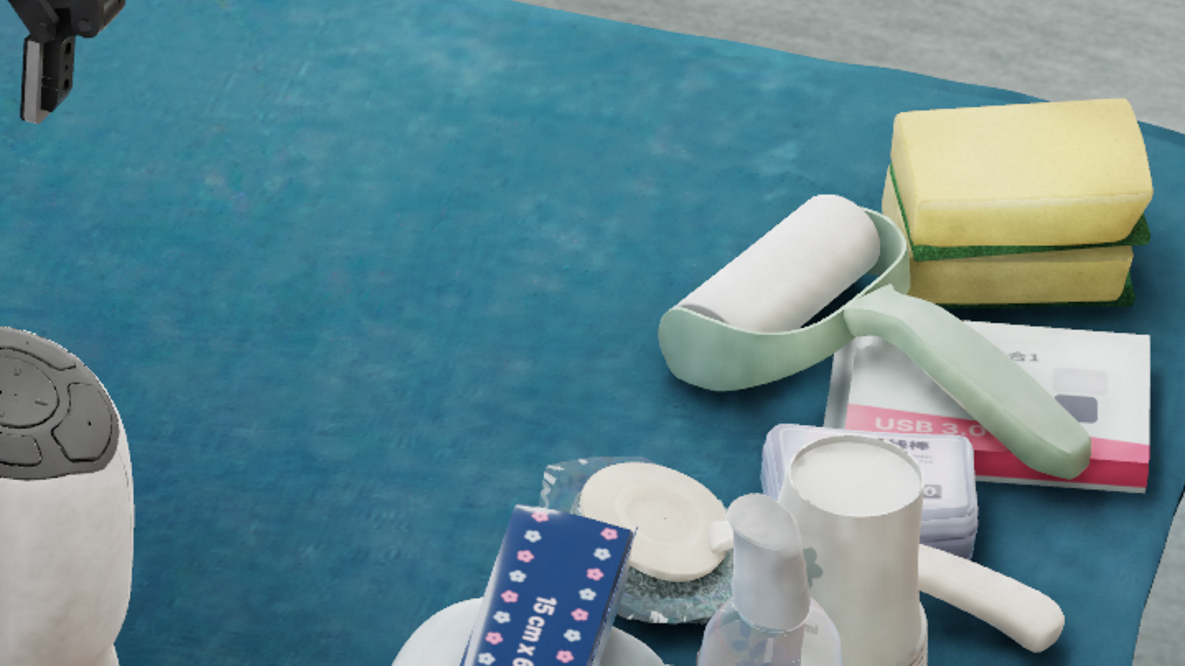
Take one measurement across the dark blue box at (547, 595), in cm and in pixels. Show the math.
True span ≈ 5.2 cm
Opposite edges: (491, 576), (614, 618)
Apparent span = √((614 - 491)² + (618 - 576)²) = 130 px
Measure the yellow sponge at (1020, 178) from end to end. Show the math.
True span ≈ 11.4 cm
Opposite edges: (895, 188), (1148, 169)
Apparent span = √((1148 - 895)² + (188 - 169)²) = 254 px
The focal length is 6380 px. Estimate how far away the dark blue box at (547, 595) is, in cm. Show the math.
Depth = focal length · true span / apparent span = 6380 · 5.2 / 130 = 255.2 cm
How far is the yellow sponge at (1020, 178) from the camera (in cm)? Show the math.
Depth = focal length · true span / apparent span = 6380 · 11.4 / 254 = 286.3 cm
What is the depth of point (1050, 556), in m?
2.734
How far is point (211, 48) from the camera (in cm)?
298.6
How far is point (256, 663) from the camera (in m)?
2.643
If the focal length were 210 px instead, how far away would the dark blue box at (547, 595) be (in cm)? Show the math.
Depth = focal length · true span / apparent span = 210 · 5.2 / 130 = 8.4 cm
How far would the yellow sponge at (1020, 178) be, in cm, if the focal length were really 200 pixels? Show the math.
Depth = focal length · true span / apparent span = 200 · 11.4 / 254 = 9.0 cm
